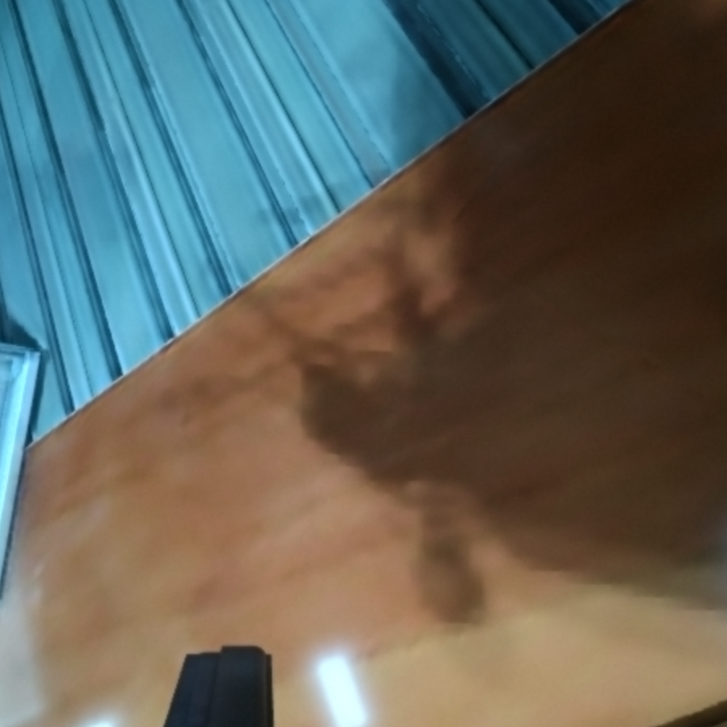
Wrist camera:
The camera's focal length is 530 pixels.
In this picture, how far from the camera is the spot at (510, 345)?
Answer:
200 millimeters
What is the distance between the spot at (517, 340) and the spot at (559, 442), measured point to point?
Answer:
36 millimeters
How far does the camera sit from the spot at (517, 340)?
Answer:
199 millimeters
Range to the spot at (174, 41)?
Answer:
290 millimeters
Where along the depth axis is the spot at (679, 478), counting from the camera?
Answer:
179 millimeters
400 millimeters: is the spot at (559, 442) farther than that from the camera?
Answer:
no
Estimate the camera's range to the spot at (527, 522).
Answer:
194 millimeters
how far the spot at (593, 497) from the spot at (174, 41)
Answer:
312 millimeters
